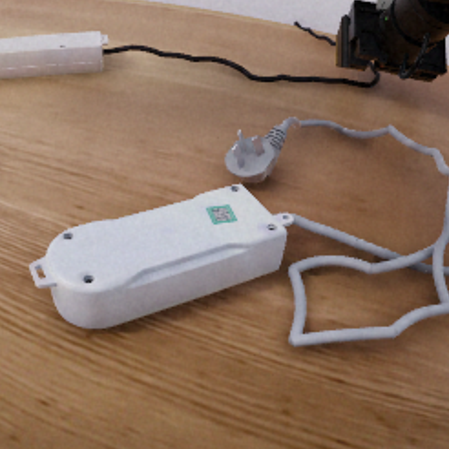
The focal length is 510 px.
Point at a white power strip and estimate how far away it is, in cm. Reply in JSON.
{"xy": [88, 274], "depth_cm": 24.5}
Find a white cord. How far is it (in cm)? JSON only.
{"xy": [256, 161], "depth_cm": 34.8}
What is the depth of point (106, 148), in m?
0.400
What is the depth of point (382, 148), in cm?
41.6
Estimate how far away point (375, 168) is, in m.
0.390
